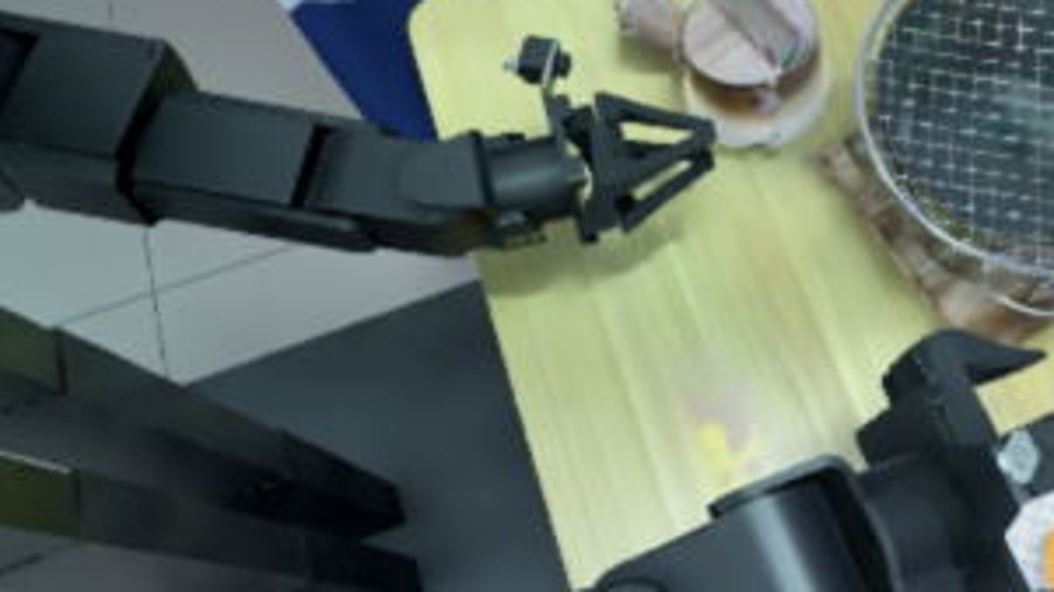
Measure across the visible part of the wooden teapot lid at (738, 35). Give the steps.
Real size ~ 9.7 cm
Endpoints: (680, 35), (808, 35)
Apparent size = 808 - 680 = 128 px
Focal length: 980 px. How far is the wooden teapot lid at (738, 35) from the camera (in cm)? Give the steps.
Distance from the camera = focal length * real size / apparent size = 980 * 9.7 / 128 = 74.3 cm
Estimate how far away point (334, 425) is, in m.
1.275
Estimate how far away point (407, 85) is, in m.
1.052
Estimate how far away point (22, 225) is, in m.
1.699
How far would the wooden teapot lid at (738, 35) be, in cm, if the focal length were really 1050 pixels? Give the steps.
Distance from the camera = focal length * real size / apparent size = 1050 * 9.7 / 128 = 79.6 cm
